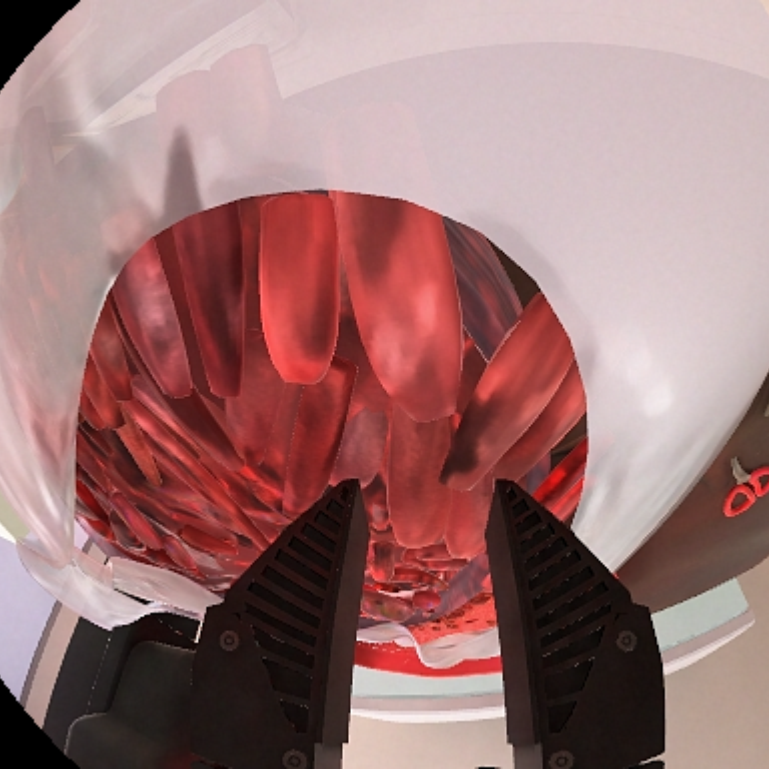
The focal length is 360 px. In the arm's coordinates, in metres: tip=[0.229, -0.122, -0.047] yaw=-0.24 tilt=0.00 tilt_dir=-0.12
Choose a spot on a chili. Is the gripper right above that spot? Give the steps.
Chili: pixel (391, 609)
Where the gripper would land: (427, 495)
Offset right in the picture ~ -0.020 m
Offset up in the picture ~ -0.116 m
Picture right, in the arm's axes = (cos(yaw), sin(yaw)) = (cos(-0.24), sin(-0.24)) = (0.971, -0.238)
Picture up, in the arm's axes = (-sin(yaw), cos(yaw)) = (0.238, 0.971)
Move = offset right * picture right + offset up * picture up = -0.020 * (0.971, -0.238) + (-0.116) * (0.238, 0.971) = (-0.047, -0.108) m
New position = tip + move = (0.229, -0.122) + (-0.047, -0.108) = (0.182, -0.230) m
Length of the move = sqrt((-0.047)**2 + (-0.108)**2) = 0.118 m
Lined up (within 0.02 m)? 0.118 >= 0.02, so no
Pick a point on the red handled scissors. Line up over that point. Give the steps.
Red handled scissors: pixel (737, 477)
Where the gripper would land: (427, 495)
Offset right in the picture ~ 0.381 m
Offset up in the picture ~ -0.182 m, ignoring height (the point only appears above the landing spot because of the viewpoint)
Picture right, in the arm's axes = (cos(yaw), sin(yaw)) = (cos(-0.24), sin(-0.24)) = (0.971, -0.238)
Picture up, in the arm's axes = (-sin(yaw), cos(yaw)) = (0.238, 0.971)
Move = offset right * picture right + offset up * picture up = 0.381 * (0.971, -0.238) + (-0.182) * (0.238, 0.971) = (0.327, -0.267) m
New position = tip + move = (0.229, -0.122) + (0.327, -0.267) = (0.556, -0.389) m
Length of the move = sqrt(0.327**2 + (-0.267)**2) = 0.422 m
Already lined up (within 0.02 m)? 0.422 >= 0.02, so no
